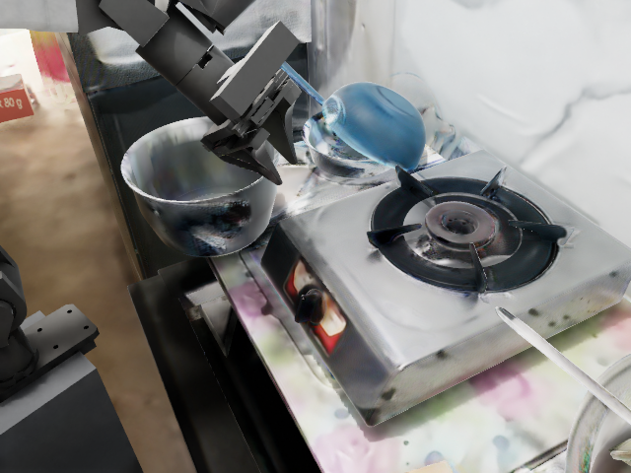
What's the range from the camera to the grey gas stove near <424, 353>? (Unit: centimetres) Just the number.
56.0
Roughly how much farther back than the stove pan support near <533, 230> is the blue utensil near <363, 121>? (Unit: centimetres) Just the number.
21.8
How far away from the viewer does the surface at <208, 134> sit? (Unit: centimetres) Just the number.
58.9
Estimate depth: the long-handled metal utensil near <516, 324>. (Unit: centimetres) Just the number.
50.7
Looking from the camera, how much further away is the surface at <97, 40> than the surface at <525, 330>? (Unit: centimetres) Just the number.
54.3
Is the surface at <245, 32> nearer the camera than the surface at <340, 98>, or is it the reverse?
surface at <340, 98>
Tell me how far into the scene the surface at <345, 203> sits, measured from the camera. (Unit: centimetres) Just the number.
75.1
